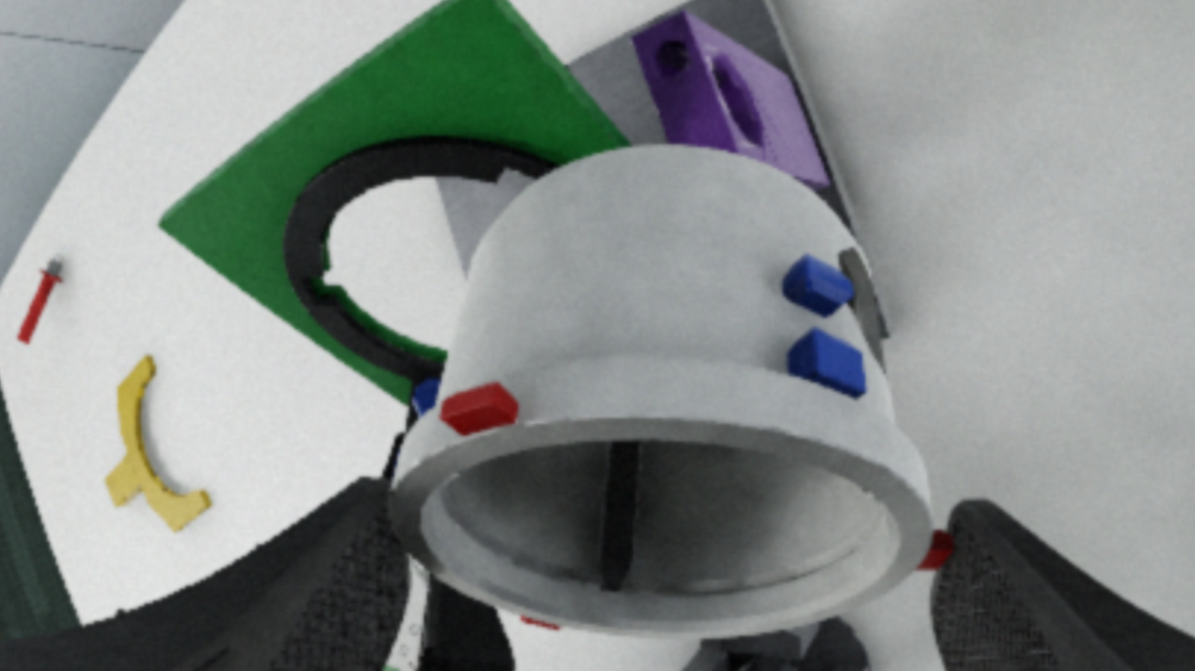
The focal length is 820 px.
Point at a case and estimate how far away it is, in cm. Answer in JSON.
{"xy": [684, 348], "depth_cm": 9.5}
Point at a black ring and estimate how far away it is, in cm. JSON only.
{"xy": [316, 207], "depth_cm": 17.5}
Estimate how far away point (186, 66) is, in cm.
39.7
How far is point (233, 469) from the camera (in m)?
0.40
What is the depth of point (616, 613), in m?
0.14
